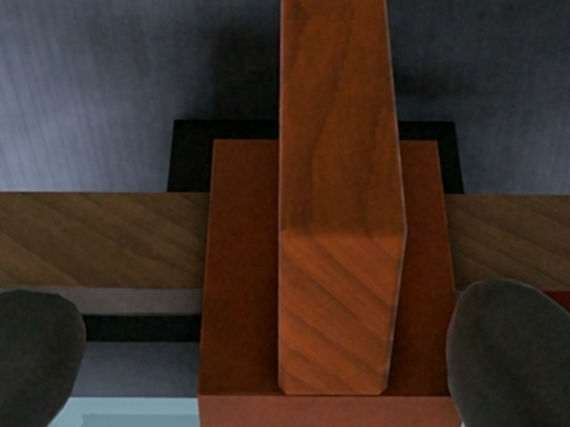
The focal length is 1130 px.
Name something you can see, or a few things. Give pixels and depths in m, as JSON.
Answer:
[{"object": "clip", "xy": [344, 328], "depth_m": 0.116}]

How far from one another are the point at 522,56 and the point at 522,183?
1.34 inches

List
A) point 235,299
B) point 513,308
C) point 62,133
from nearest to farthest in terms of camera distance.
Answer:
point 513,308, point 235,299, point 62,133

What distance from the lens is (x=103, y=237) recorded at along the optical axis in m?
0.15

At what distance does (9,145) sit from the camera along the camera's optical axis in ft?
0.70

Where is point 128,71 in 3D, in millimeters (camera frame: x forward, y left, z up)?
(199, 28, 25)

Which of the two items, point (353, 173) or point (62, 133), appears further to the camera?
point (62, 133)

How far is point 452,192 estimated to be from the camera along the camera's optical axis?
19.7cm

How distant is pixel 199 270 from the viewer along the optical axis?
0.14 metres

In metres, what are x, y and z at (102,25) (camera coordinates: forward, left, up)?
(0.191, 0.031, 0.032)

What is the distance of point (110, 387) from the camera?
5.75 inches

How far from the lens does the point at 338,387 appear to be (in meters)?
0.12

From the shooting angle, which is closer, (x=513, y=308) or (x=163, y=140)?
(x=513, y=308)

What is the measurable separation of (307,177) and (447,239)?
0.04 meters

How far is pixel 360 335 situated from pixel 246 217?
3.1 centimetres

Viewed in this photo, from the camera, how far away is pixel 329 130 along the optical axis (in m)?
0.11

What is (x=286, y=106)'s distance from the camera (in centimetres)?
11.6

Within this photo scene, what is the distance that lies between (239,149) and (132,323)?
0.03 meters
